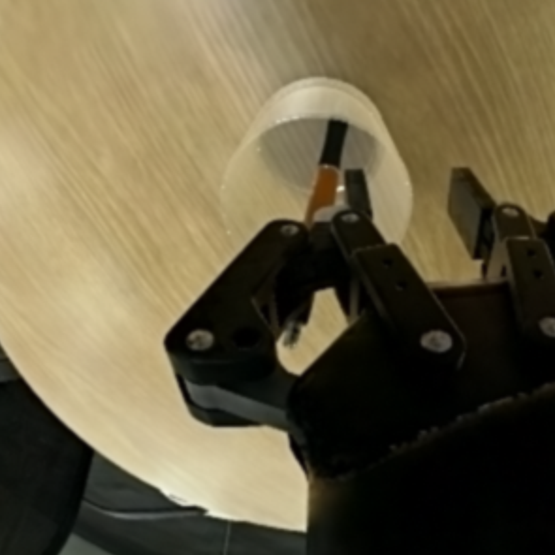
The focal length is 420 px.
### In three-dimensional space, how far apart are point <362, 200> and point <326, 25> in centimeters? Answer in JSON.
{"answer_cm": 13.0}

### Let me check the distance from point <544, 286> to point <459, 44>. (Unit: centimeters) Answer in JSON.
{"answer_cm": 18.3}

### How far apart are point <544, 209> and point <362, 397> in real space, point to point in centimeters? Answer in JSON.
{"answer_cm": 25.7}

### what depth is point <544, 209> at
(Unit: centimeters) Answer in JSON.
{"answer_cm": 25.7}

